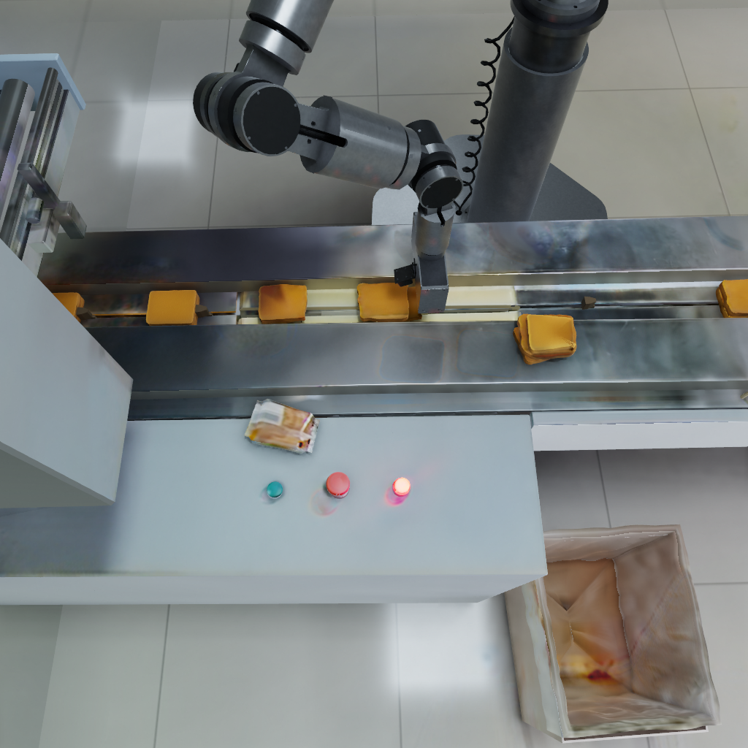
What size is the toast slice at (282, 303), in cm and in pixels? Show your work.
True size ~ 8.7 cm
Endpoints: (258, 303), (307, 303)
Size in the image = 307 - 258 = 49 px
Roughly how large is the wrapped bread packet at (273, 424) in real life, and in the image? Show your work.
True size ~ 11.2 cm
Endpoints: (251, 417), (314, 439)
Size in the image = sqrt((314 - 251)**2 + (439 - 417)**2) = 67 px
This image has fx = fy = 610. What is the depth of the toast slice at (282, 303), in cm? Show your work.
Depth = focal length * true size / size in the image = 610 * 8.7 / 49 = 108.3 cm
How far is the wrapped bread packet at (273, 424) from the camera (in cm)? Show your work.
Depth = focal length * true size / size in the image = 610 * 11.2 / 67 = 102.0 cm
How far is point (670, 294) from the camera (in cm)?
111.7
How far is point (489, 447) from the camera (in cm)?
100.7
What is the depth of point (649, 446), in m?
1.144
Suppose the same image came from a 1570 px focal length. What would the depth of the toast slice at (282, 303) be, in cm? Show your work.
Depth = focal length * true size / size in the image = 1570 * 8.7 / 49 = 278.8 cm
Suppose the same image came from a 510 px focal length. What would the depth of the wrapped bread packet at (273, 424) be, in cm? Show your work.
Depth = focal length * true size / size in the image = 510 * 11.2 / 67 = 85.3 cm
